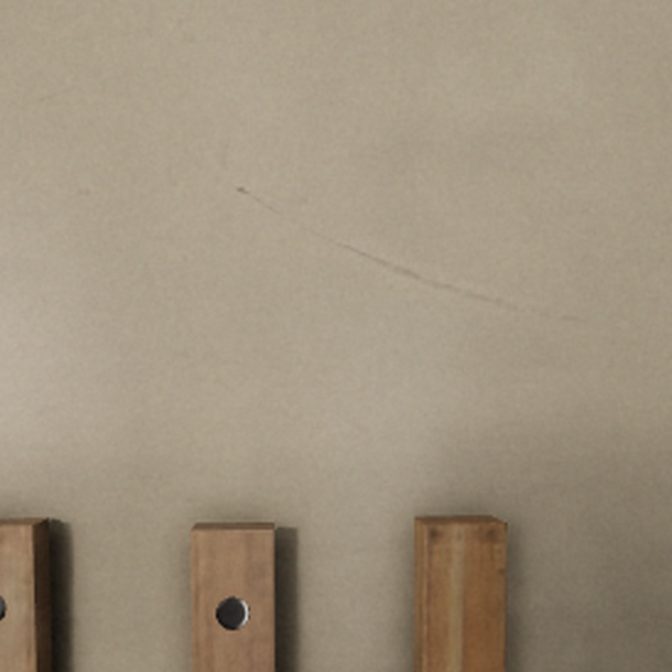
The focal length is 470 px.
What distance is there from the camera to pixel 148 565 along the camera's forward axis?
9.2 centimetres

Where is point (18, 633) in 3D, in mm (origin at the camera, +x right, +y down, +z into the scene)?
(-67, 62, 78)

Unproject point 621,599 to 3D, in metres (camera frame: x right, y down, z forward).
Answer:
(0.064, 0.062, 0.107)

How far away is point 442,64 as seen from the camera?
0.121 metres

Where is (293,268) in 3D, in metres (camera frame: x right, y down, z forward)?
(-0.011, -0.013, 0.108)

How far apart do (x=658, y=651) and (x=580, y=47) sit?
0.136m

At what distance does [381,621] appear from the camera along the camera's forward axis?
3.83 inches

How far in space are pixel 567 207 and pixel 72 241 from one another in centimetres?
11.0

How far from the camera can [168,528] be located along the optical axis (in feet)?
0.308

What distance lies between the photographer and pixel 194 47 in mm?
113

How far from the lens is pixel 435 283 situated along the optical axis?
112mm

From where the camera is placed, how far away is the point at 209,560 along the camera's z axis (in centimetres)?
8.7

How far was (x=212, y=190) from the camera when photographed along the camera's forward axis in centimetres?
10.8

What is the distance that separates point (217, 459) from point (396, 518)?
4.3cm

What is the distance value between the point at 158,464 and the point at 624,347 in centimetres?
10.8

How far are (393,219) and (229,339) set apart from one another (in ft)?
0.147

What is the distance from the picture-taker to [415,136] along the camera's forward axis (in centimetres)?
11.7

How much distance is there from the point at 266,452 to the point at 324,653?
4.8 cm
